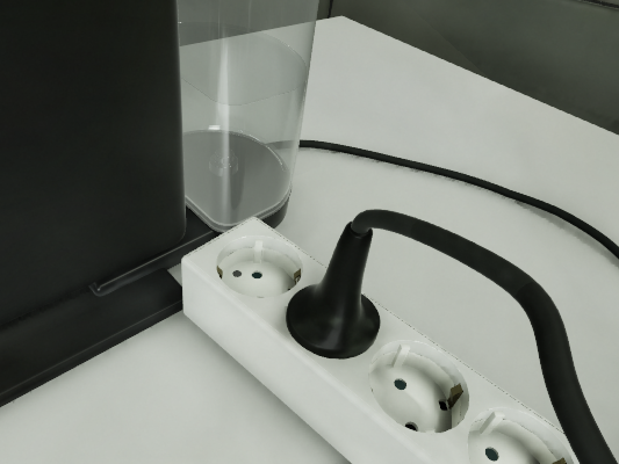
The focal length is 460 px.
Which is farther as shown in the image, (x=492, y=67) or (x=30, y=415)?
(x=492, y=67)

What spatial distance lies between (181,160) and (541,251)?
0.244 m

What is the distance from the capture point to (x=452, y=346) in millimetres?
240

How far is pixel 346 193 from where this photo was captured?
12.94 inches

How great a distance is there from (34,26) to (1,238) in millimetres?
79

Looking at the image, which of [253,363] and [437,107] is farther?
[437,107]

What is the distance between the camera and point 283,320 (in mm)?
186

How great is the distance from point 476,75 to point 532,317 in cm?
52.3

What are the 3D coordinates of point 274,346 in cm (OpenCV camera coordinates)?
(-1.4, 4.6, 18.4)

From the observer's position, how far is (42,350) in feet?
0.643

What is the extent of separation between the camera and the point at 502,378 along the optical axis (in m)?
0.230

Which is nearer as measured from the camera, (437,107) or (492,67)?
(437,107)

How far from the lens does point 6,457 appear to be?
0.171 meters

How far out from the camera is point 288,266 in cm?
22.7

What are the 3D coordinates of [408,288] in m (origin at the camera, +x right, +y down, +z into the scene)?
(0.058, 0.033, 0.267)

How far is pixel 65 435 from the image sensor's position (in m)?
0.179

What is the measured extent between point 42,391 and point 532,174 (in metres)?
0.380
